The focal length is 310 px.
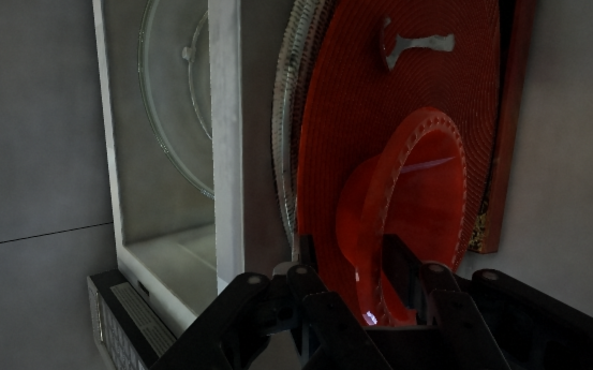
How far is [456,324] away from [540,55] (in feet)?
1.712

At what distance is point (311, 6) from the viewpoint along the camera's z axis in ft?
0.562

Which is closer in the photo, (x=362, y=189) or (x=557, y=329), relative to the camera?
(x=557, y=329)

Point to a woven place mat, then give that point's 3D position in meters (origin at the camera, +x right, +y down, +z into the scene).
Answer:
[298, 42], at (0.001, -0.080, 0.169)

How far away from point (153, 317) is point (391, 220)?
9.33 inches

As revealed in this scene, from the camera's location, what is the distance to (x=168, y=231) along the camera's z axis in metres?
0.399

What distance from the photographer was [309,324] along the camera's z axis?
0.318 ft

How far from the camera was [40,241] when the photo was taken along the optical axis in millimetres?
350

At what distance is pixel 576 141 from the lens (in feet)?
1.397

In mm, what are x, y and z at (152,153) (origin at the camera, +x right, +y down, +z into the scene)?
(-173, -38, 368)

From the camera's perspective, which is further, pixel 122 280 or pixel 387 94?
pixel 122 280

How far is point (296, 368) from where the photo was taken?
22.4cm

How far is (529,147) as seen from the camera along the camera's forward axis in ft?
1.521

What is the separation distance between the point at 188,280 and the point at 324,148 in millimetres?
192

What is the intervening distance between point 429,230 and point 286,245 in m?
0.127

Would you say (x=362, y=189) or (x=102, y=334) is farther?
(x=102, y=334)

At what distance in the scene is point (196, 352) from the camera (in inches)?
3.26

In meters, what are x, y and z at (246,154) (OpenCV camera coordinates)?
(-0.027, -0.016, 0.162)
